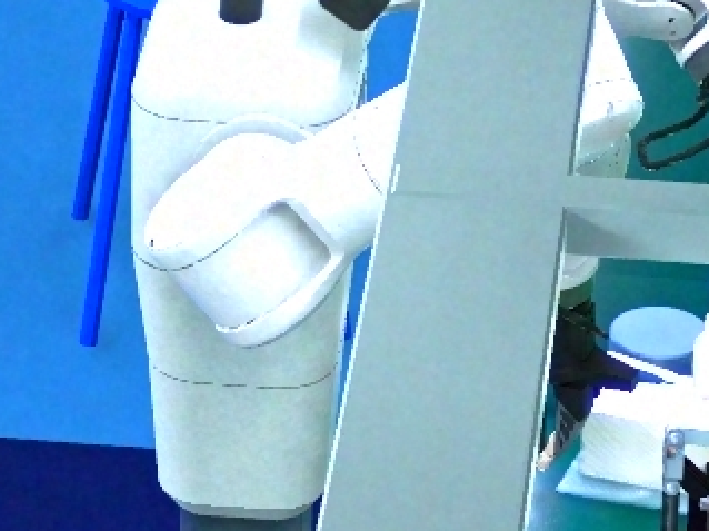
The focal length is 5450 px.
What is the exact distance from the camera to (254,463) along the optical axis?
4.335 m

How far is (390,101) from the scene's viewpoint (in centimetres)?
398.0

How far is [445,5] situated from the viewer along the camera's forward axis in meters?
2.820

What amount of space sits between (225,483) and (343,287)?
0.668 feet

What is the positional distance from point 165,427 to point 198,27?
34.2 cm

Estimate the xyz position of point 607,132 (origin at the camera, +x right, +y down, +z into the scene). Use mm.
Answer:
(183, -96, 3943)

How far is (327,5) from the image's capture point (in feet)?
13.584

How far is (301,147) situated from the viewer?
4026 mm

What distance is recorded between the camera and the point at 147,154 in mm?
4183

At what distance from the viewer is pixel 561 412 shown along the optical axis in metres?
4.377

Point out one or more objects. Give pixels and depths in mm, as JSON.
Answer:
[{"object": "translucent plastic sheet", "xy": [652, 496], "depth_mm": 4763}]

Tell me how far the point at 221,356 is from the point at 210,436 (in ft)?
0.270

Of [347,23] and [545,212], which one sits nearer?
[545,212]

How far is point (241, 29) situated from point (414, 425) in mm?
1758

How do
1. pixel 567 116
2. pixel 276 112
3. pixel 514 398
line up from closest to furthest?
pixel 514 398 → pixel 567 116 → pixel 276 112

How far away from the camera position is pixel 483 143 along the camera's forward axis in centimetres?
269.4

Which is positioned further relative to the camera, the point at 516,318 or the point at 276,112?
the point at 276,112

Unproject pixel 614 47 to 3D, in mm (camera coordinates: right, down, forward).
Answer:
(188, -158, 3944)
